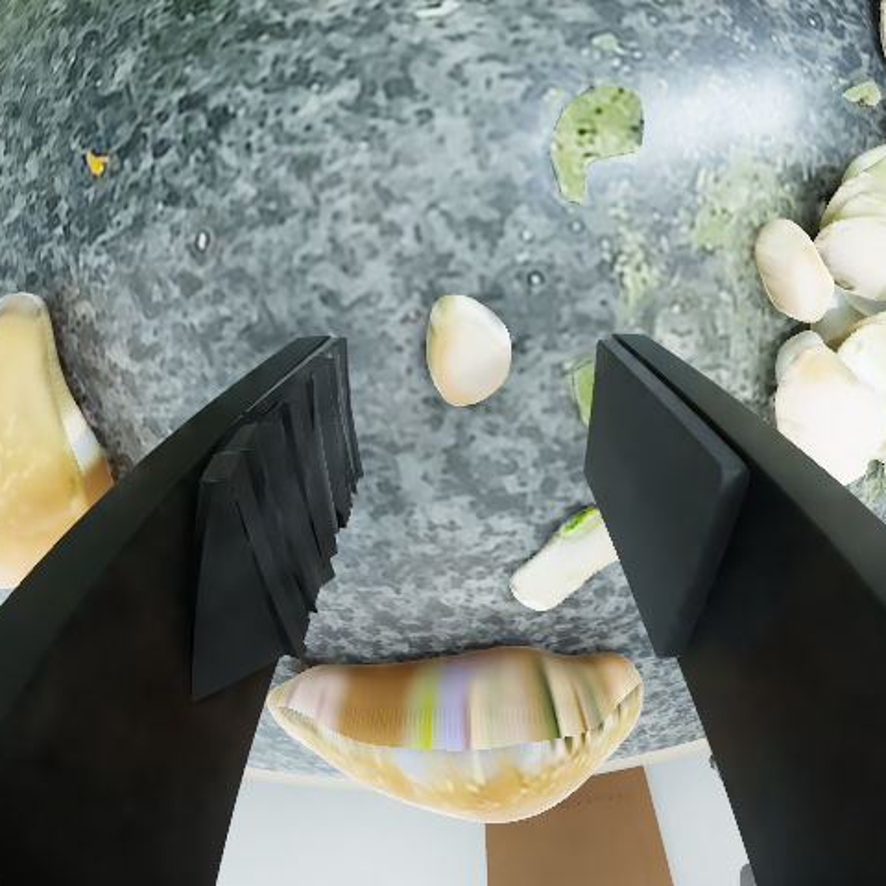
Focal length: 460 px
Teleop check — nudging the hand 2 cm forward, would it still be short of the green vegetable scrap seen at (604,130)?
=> yes
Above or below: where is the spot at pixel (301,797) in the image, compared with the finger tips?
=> In the image, the spot at pixel (301,797) is below the finger tips.
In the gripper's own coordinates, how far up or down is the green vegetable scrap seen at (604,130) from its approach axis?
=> The gripper should go 5.9 cm up.
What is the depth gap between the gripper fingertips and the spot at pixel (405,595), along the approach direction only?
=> Looks like 4.1 cm.
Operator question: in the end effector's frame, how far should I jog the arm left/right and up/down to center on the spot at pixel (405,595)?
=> It's 2.6 cm to the left and 8.9 cm down in the gripper's frame.
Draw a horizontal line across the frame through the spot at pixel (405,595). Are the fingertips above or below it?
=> The fingertips appear above the spot at pixel (405,595) in the frame.
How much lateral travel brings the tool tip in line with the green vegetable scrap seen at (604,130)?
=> It's 3.3 cm to the right.
